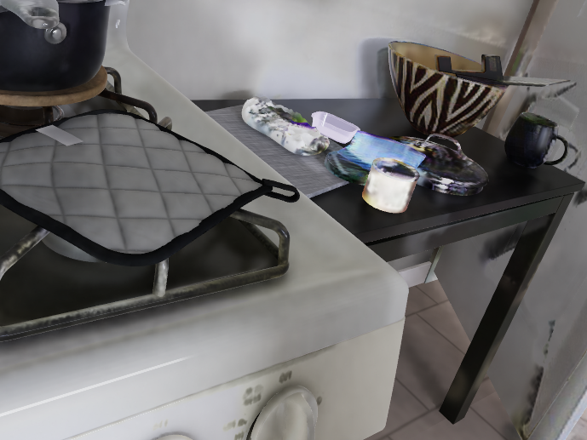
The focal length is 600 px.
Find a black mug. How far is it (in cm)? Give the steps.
Pixel: (532, 128)
Opposite edges: (529, 167), (546, 117)
Apparent size = √((546 − 529)² + (167 − 117)²) = 53 px
Real size ≈ 12.6 cm
Depth = focal length × real size ÷ apparent size = 600 × 12.6 ÷ 53 = 142.6 cm
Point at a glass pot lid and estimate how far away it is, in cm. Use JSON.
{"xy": [452, 176], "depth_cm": 111.1}
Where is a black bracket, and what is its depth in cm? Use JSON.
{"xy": [488, 71], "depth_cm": 127.6}
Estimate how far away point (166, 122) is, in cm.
54.8
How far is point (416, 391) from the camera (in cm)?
167.4
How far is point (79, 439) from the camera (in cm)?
29.9
